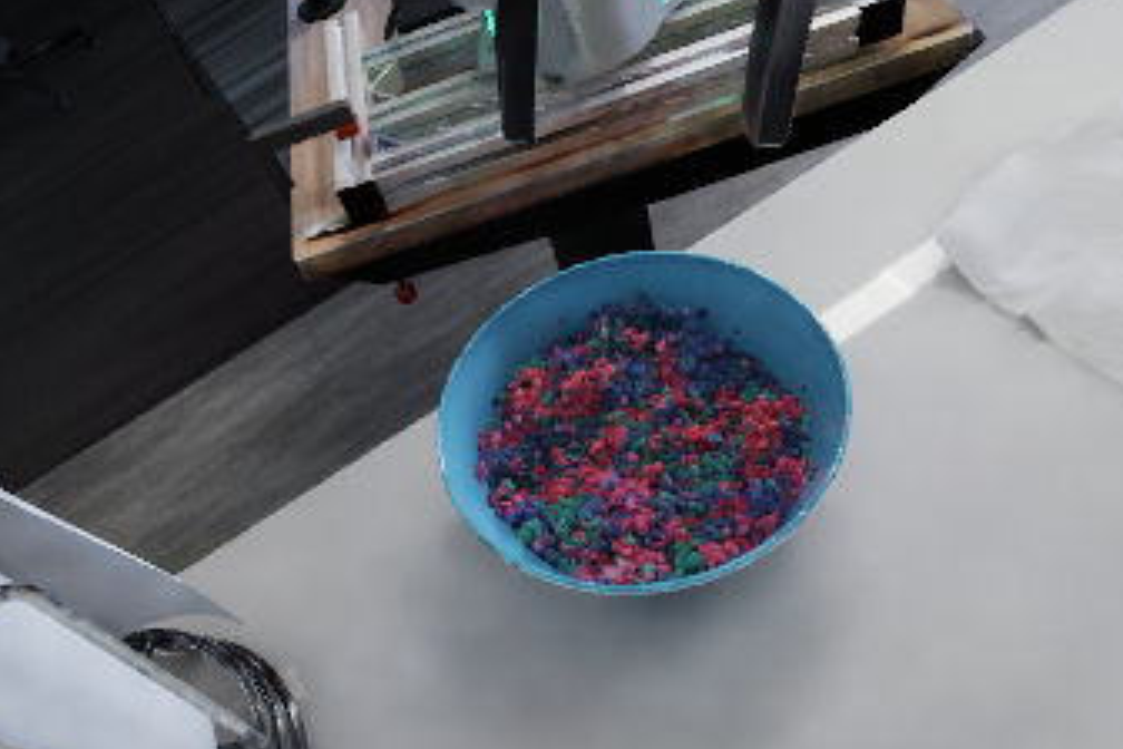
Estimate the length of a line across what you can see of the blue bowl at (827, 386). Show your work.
True span: about 17.6 cm
Opposite edges: (437, 422), (851, 422)
Apparent span = 851 - 437 = 414 px
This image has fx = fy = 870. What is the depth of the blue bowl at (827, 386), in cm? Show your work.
Depth = focal length * true span / apparent span = 870 * 17.6 / 414 = 37.0 cm
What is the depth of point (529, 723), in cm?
37.7
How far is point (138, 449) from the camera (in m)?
1.807
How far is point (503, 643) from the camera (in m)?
0.402
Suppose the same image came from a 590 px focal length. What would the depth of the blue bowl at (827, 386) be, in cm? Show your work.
Depth = focal length * true span / apparent span = 590 * 17.6 / 414 = 25.1 cm
